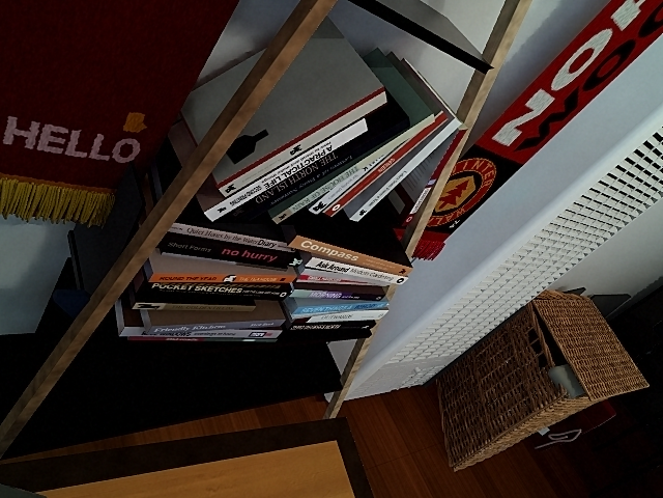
Operator: Distance from camera: which is greater, the book seen at 212,200 or the surface at 605,154? Use a full sentence.
Robot: Of the book seen at 212,200 and the surface at 605,154, the one with the larger depth is the surface at 605,154.
Operator: Which has the larger distance to the camera, the surface at 414,466 or the surface at 103,188? Use a full sentence.
Robot: Comparing the surface at 103,188 and the surface at 414,466, the more distant object is the surface at 414,466.
Operator: what is distance of the surface at 462,464 to the camera
Roughly is fine. Use a full sentence.
Robot: The estimated depth of the surface at 462,464 from the camera is 65 in.
Operator: If I'm looking through this camera, how far away is the surface at 42,462? Roughly is fine. Use a full sentence.
Robot: The surface at 42,462 appears at a camera distance of 18 in.
Operator: How far away does the surface at 1,388 sit from the point where this was shot? Roughly is fine. Use a full sentence.
Robot: The surface at 1,388 has a depth from the camera of 31 in.
Operator: what depth is the surface at 15,73 at
Roughly is fine. Use a full sentence.
Robot: The camera's distance to the surface at 15,73 comes out to 18 in.
Operator: Any idea how far the book seen at 212,200 is from the surface at 42,462? Roughly is fine. Use a full sentence.
Robot: The actual distance between the book seen at 212,200 and the surface at 42,462 is close to 12 in.
Operator: Estimate the real-world distance between the surface at 103,188 and the surface at 1,388. Roughly is fine. Use a full sentence.
Robot: Going straight from the surface at 103,188 to the surface at 1,388 covers 16 in.
